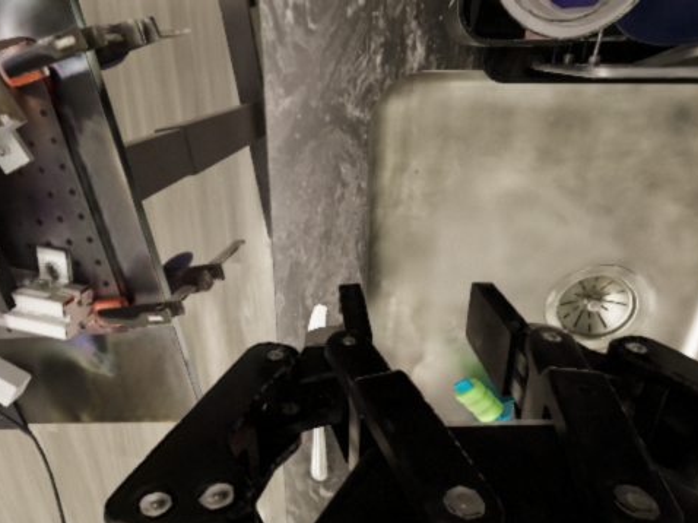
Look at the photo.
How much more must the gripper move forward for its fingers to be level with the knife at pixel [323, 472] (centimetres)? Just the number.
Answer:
27.1
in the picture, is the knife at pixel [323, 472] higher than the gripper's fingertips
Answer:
no
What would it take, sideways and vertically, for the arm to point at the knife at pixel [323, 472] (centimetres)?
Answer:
2.3 to the left, 34.1 down
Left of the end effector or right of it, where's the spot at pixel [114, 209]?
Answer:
left
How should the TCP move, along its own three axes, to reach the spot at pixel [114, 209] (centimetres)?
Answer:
23.8 to the left, 5.3 down, 34.6 forward
